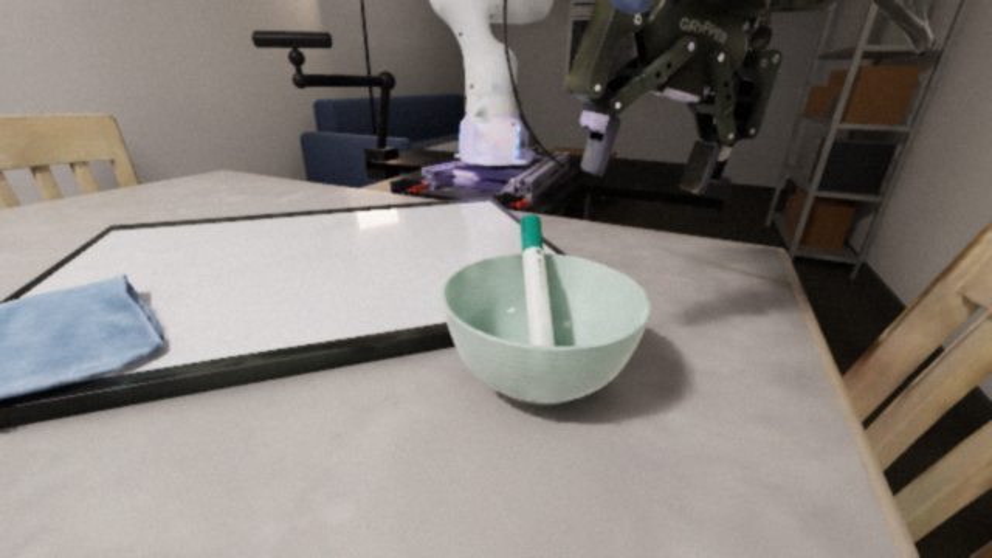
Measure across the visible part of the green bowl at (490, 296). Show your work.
Actual size ≈ 12.4 cm
Edges: (449, 328), (644, 328)
Apparent size = 644 − 449 = 195 px
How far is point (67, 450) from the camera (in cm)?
26.7
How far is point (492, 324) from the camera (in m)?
0.369
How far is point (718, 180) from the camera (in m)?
1.000
